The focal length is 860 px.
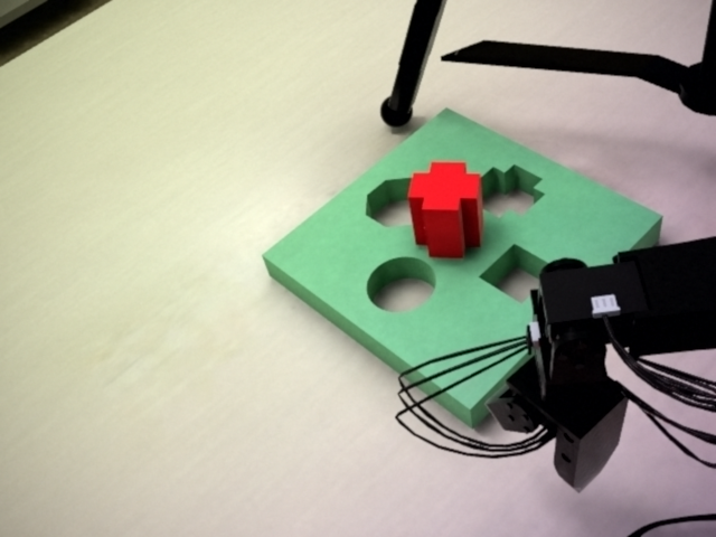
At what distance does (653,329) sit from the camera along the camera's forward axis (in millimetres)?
288

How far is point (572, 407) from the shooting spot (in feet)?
1.085

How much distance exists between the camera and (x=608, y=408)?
1.078 feet

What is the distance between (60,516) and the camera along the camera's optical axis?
1.535 feet

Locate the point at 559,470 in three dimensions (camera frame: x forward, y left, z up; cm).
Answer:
(35.2, -8.3, -8.3)

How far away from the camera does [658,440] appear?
1.444 feet

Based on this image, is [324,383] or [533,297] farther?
[324,383]

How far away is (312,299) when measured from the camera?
0.519m

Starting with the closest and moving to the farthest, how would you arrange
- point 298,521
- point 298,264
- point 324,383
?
point 298,521 → point 324,383 → point 298,264

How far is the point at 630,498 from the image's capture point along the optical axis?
1.388 ft

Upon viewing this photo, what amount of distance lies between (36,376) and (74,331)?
37 millimetres

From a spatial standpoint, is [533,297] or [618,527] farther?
[618,527]

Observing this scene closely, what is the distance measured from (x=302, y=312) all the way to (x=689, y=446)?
23.3 cm

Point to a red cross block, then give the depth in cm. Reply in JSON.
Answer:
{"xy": [460, 224], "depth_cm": 48.6}

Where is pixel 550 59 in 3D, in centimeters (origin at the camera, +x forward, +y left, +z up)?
(54.3, -12.2, 13.2)

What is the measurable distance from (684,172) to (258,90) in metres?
0.328

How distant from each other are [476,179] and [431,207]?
0.032m

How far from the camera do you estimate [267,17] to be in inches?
29.58
